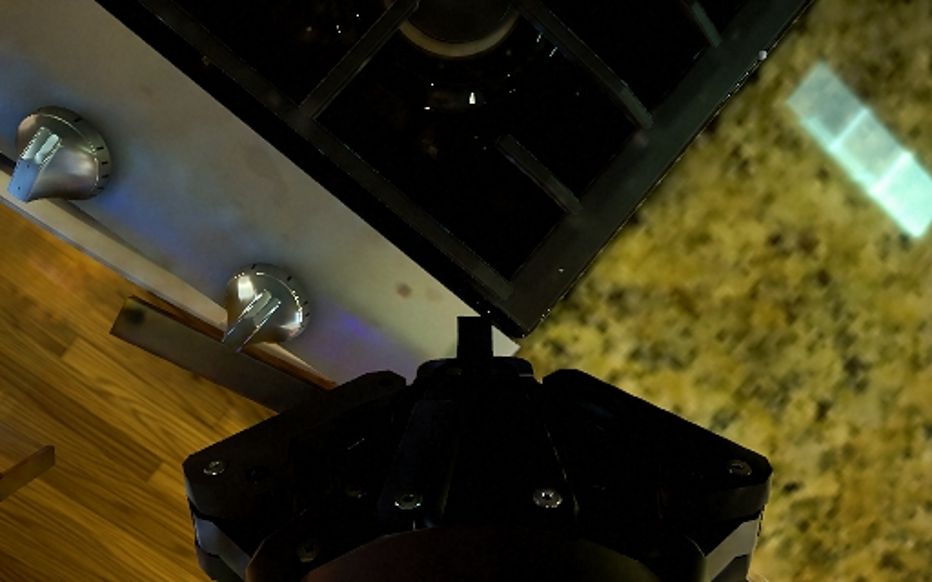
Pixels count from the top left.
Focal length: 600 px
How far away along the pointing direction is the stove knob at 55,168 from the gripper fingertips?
It's 10.3 centimeters.

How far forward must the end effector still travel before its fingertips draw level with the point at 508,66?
Approx. 17.5 centimeters.

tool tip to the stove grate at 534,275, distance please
Around 13.1 centimeters to the stove grate.

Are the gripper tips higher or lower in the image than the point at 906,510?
The gripper tips are higher in the image.

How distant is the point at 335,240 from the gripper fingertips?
It measures 13.6 centimeters.

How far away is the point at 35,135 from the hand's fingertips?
I estimate 23.8 centimeters.

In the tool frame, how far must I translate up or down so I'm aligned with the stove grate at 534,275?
The up/down offset of the stove grate at 534,275 from the tool axis, in the gripper frame, is 1.9 centimeters down.

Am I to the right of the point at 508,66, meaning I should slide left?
Nope.

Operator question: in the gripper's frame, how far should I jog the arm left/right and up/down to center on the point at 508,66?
In the gripper frame, pointing the fingers straight at the point at 508,66 calls for a shift of 2.2 centimeters right and 9.0 centimeters up.

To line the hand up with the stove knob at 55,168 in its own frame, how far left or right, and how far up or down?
Move the gripper 20.2 centimeters left and 4.4 centimeters up.

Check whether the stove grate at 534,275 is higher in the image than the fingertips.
Yep.

